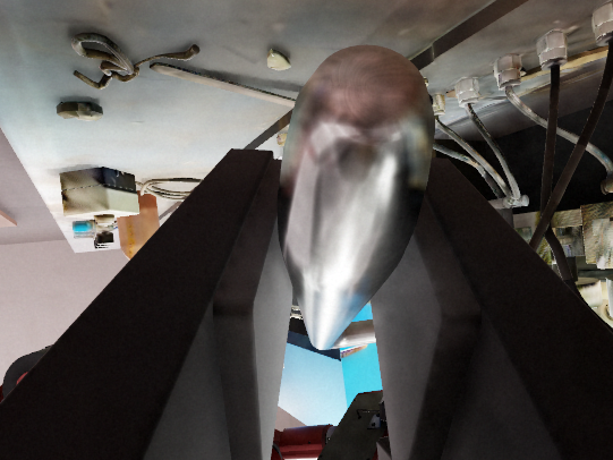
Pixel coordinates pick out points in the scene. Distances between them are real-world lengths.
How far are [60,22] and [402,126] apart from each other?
296 mm

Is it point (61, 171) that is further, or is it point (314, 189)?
point (61, 171)

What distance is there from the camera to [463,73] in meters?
0.354

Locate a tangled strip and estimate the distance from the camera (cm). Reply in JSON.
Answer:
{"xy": [120, 59], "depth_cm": 28.2}

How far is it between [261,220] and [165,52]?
0.297 m

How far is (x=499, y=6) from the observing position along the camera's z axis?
267 millimetres

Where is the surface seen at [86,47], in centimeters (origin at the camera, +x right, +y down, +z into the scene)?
(-14.3, -11.9, 28.0)

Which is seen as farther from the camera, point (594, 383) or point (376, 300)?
point (376, 300)

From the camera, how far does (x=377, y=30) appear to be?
0.293m

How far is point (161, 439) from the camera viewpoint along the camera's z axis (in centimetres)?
2.1

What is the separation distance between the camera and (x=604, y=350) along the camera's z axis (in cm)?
2.5

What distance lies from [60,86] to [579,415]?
0.393 m

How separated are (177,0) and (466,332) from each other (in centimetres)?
26.5

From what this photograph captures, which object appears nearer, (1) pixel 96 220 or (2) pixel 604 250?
(2) pixel 604 250

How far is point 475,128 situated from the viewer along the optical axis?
556mm

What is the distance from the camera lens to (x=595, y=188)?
509mm

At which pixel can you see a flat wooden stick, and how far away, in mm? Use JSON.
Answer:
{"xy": [290, 101], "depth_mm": 378}

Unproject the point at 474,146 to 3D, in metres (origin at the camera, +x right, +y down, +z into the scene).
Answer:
(0.267, -0.131, 0.628)

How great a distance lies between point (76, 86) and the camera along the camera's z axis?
0.336 meters
